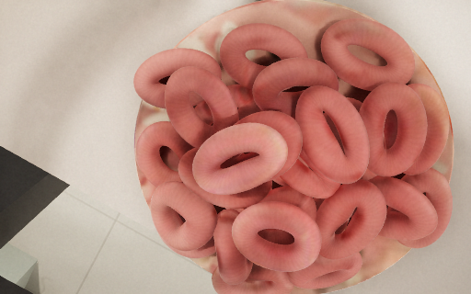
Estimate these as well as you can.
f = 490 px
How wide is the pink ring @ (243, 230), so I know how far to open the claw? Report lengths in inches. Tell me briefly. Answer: Width-wise, the pink ring @ (243, 230) comes in at 1.0 inches.
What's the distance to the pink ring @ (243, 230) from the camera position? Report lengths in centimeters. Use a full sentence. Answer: Seen from the camera, the pink ring @ (243, 230) lies at a depth of 14.1 centimeters.
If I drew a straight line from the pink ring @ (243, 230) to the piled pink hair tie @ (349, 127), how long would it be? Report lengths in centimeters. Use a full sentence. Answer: Measured in 3D, the distance from the pink ring @ (243, 230) to the piled pink hair tie @ (349, 127) is 4.2 centimeters.
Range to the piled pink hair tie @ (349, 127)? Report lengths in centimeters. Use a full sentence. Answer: Measured from the camera, the piled pink hair tie @ (349, 127) is 13.0 centimeters away.
